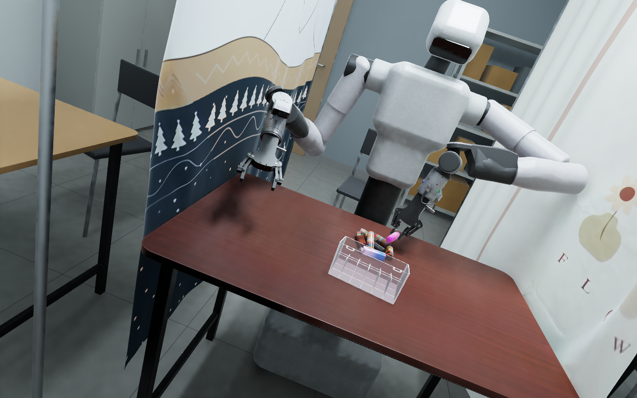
What's the z-distance of the spot at pixel <409, 220> from the camera? A rough figure will do.
The depth is 109 cm.

For this image, determine the depth of the clear plastic organizer at <381, 284>. A rough figure will do.
The clear plastic organizer at <381, 284> sits about 87 cm away.

Is the spot at pixel <86, 195> nearer to the camera than the spot at pixel <493, 179>, or the other way round?
I'd say the spot at pixel <493, 179>.

How far does the spot at pixel <210, 330> lie from the point of view of this shot? A rough figure will do.
That's 152 cm.

Which has the lower depth value, the spot at pixel <458, 53> or the spot at pixel <116, 131>?
That would be the spot at pixel <458, 53>.

What's the range from the camera to the spot at pixel <317, 365>? A rough figure will do.
That's 138 cm.

Any idea how far the clear plastic organizer at <381, 284> is from the spot at pixel <210, 330>? A rough figure will do.
~94 cm

